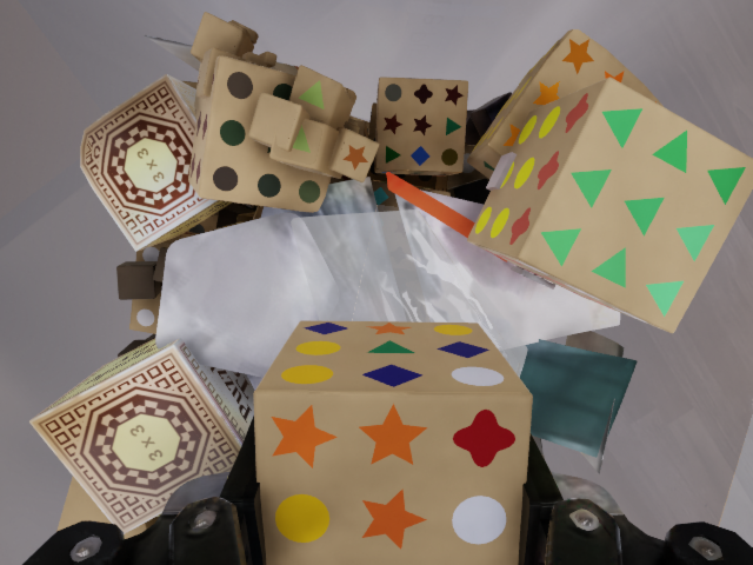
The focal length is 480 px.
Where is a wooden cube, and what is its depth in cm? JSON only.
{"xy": [614, 203], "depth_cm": 13.9}
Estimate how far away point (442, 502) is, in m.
0.101
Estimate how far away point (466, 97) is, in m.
0.227
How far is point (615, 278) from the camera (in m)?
0.142
